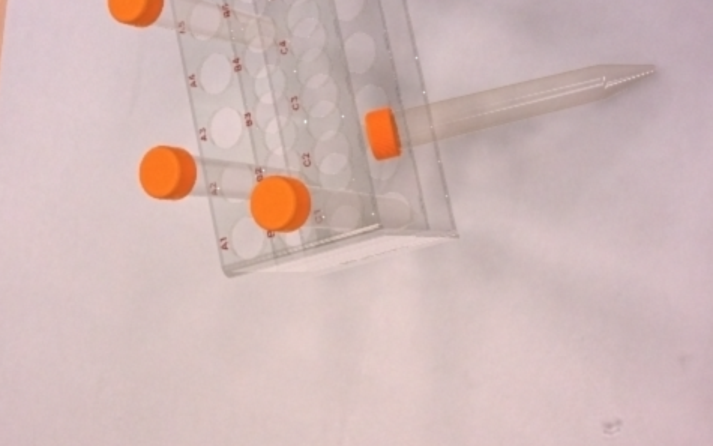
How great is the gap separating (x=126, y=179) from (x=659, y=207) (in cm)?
27.6

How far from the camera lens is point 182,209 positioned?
0.69 metres

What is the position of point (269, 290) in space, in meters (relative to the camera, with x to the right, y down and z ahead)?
(-0.041, 0.032, 0.669)

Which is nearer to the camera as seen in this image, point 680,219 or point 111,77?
point 680,219

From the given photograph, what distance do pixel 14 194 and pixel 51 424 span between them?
0.12 meters

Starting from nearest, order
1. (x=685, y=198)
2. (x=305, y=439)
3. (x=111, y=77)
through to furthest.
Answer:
(x=685, y=198) < (x=305, y=439) < (x=111, y=77)

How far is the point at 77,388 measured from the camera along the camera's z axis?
0.72 m

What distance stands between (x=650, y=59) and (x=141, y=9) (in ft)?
0.68

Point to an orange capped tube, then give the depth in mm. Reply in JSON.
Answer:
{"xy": [180, 11], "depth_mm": 574}

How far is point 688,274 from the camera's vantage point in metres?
0.57

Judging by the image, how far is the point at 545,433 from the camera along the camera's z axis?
1.963 feet

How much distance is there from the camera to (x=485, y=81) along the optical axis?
2.020 feet

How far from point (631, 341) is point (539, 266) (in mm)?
51

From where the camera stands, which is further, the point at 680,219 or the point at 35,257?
the point at 35,257

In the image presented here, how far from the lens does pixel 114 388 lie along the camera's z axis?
713 millimetres

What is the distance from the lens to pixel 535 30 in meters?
0.60

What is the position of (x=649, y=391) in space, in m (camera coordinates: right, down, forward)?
(0.119, 0.068, 0.576)

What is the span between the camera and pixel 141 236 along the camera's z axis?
70.6 cm
